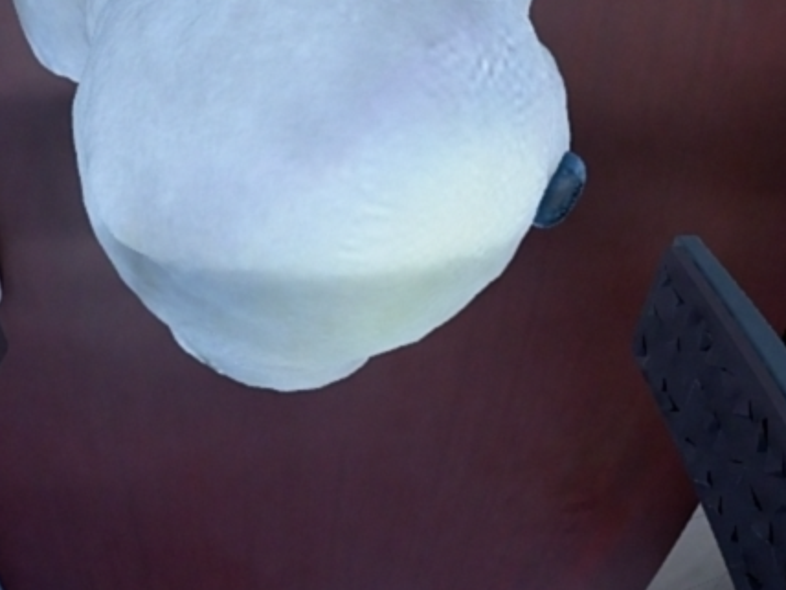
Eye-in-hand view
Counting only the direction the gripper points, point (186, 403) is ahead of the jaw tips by 17 cm.
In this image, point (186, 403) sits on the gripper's left.
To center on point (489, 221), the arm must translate right.
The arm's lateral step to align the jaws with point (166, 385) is 9 cm left.
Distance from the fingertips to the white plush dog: 4 cm.
